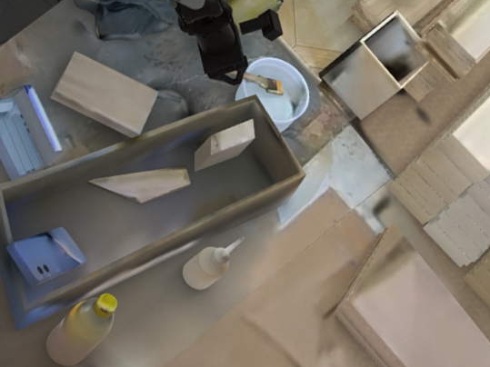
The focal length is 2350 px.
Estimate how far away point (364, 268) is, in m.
3.83
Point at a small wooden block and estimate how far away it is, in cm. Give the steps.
Pixel: (133, 101)
Edges: (61, 73), (147, 116)
Apparent span = √((147 − 61)² + (116 − 73)²) = 96 px
Physical span ≈ 15.1 cm
Depth = focal length × physical span / apparent span = 2350 × 15.1 / 96 = 369.6 cm
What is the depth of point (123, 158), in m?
3.69
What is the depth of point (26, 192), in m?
3.58
